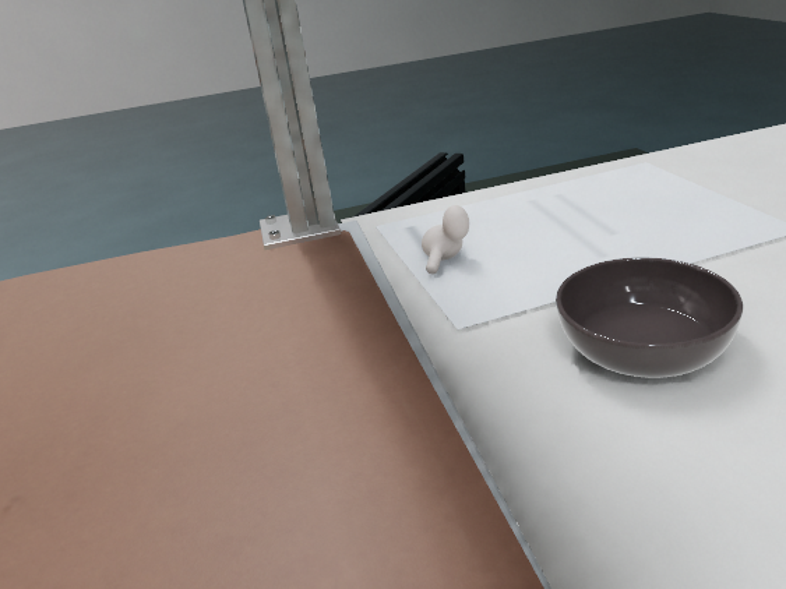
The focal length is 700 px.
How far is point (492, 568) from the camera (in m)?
0.29
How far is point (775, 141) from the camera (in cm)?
76.5
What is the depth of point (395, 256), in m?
0.61
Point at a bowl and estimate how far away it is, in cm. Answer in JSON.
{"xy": [651, 320], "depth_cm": 46.3}
